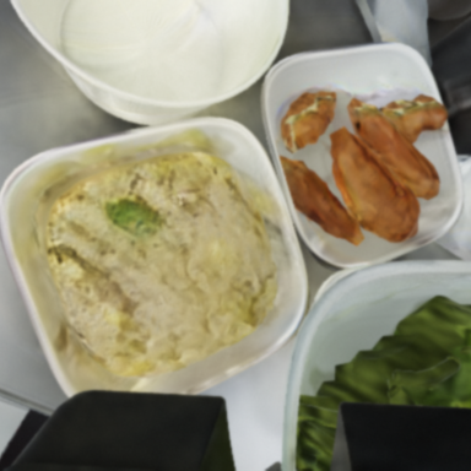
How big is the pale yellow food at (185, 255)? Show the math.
Actual size ≈ 11.8 cm
Edge pixels: (60, 297), (264, 229)
Apparent size = √((264 − 60)² + (297 − 229)²) = 215 px
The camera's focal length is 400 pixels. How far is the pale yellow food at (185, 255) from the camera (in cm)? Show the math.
Depth = focal length × actual size ÷ apparent size = 400 × 11.8 ÷ 215 = 22.0 cm
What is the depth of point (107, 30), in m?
0.27
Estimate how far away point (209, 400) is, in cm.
4.8
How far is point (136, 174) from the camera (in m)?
0.23
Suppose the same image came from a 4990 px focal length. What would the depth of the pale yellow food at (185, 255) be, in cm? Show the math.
Depth = focal length × actual size ÷ apparent size = 4990 × 11.8 ÷ 215 = 273.9 cm
